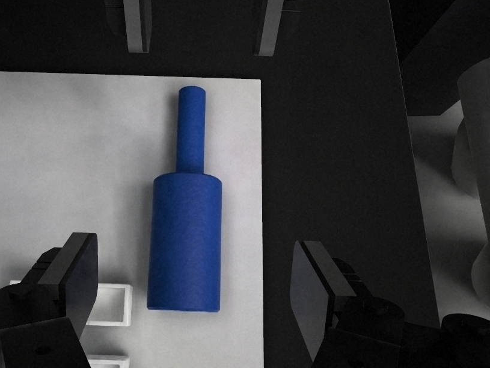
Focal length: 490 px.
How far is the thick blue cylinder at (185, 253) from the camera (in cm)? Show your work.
Actual size ≈ 6.0 cm
Edges: (183, 311), (188, 171)
Size in pixels = √((188 − 183)² + (311 − 171)²) = 140 px
Depth = focal length × actual size / size in pixels = 490 × 6.0 / 140 = 21.0 cm
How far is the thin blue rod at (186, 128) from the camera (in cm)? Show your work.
Actual size ≈ 1.4 cm
Edges: (177, 128), (204, 130)
Size in pixels = √((204 − 177)² + (130 − 128)²) = 27 px
Depth = focal length × actual size / size in pixels = 490 × 1.4 / 27 = 25.4 cm
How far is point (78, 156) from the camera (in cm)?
25.7
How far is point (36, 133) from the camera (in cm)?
26.1
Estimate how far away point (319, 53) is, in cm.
28.0
